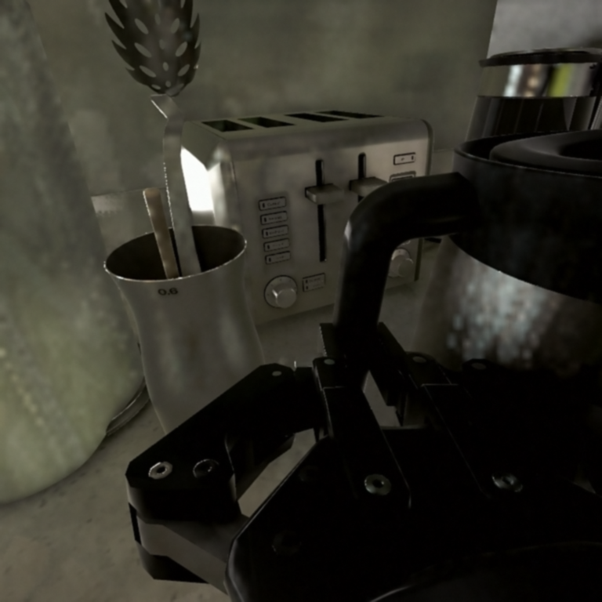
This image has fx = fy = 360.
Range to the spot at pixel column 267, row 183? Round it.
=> The depth is 13 inches.
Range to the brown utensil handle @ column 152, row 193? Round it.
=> The depth is 6 inches.
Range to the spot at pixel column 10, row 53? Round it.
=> The depth is 8 inches.
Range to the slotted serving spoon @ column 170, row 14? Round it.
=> The depth is 10 inches.
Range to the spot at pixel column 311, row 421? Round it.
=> The depth is 5 inches.
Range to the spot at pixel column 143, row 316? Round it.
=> The depth is 8 inches.
